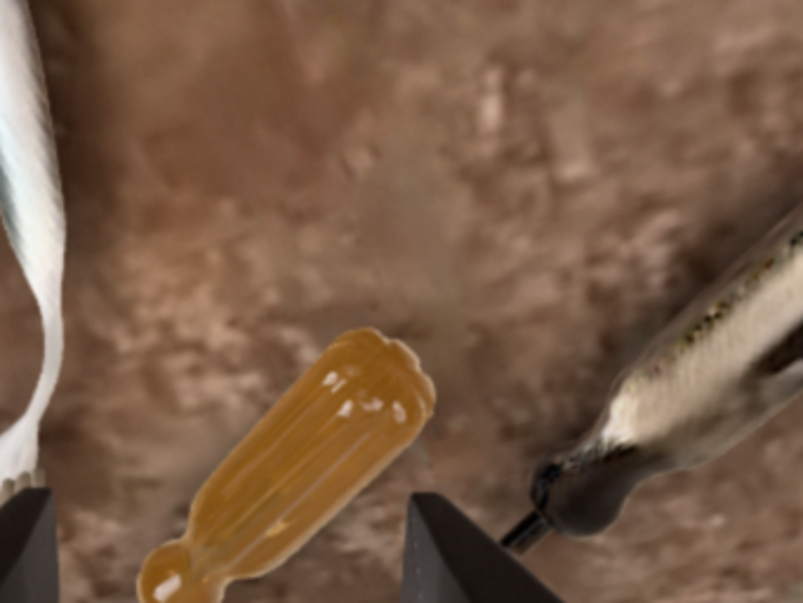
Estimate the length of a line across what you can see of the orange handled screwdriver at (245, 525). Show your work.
Physical span ~ 1.6 cm
Endpoints: (204, 485), (282, 562)
Apparent span = sqrt((282 - 204)**2 + (562 - 485)**2) = 110 px
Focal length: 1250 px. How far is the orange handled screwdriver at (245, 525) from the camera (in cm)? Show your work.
Distance from the camera = focal length * physical span / apparent span = 1250 * 1.6 / 110 = 18.2 cm
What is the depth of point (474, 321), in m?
0.180
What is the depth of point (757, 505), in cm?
20.4
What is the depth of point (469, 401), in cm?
19.0
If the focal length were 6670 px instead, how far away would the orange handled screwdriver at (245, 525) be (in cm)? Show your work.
Distance from the camera = focal length * physical span / apparent span = 6670 * 1.6 / 110 = 97.0 cm
